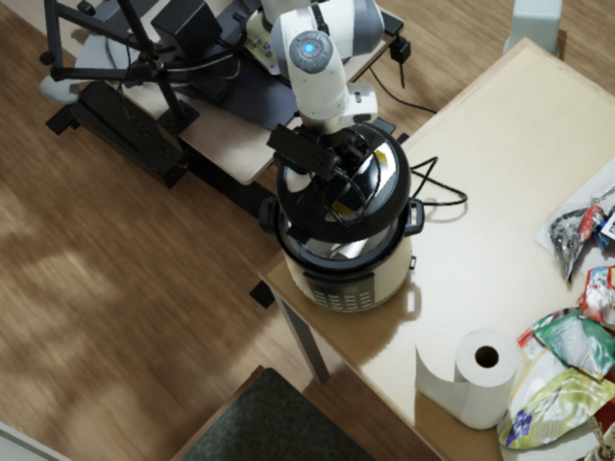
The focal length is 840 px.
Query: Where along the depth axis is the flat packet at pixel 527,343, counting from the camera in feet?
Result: 5.7 ft.
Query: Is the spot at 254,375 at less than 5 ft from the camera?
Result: No.
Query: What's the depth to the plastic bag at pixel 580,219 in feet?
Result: 5.9 ft.
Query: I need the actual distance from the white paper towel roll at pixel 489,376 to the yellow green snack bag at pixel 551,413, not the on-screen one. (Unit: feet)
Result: 0.8 ft.
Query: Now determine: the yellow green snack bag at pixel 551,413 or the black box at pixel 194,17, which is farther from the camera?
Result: The black box.
